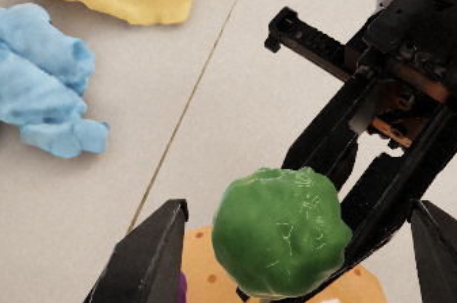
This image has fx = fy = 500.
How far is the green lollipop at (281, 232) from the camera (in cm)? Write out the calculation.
Real size: about 2.7 cm
Endpoints: (223, 269), (338, 198)
Size in the image = sqrt((338 - 223)^2 + (269 - 198)^2) = 135 px
Depth = focal length * real size / size in the image = 500 * 2.7 / 135 = 10.0 cm
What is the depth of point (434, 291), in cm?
8.7
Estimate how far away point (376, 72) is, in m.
0.147
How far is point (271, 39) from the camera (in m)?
0.187
